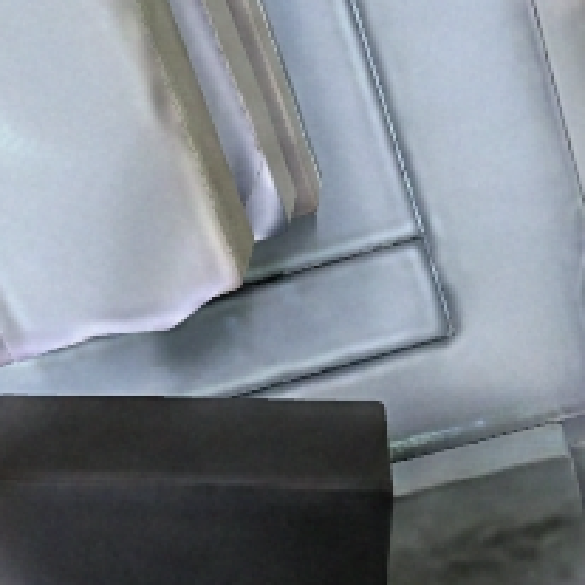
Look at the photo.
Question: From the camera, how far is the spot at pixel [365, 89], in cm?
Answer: 27.2 centimetres.

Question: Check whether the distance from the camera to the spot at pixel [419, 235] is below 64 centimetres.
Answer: Yes.

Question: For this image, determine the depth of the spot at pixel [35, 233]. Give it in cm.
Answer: 19.6 centimetres.

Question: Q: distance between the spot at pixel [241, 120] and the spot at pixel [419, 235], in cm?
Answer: 7.8 centimetres.

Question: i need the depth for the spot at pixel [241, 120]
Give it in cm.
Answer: 21.1 centimetres.

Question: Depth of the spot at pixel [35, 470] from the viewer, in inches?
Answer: 5.5 inches.

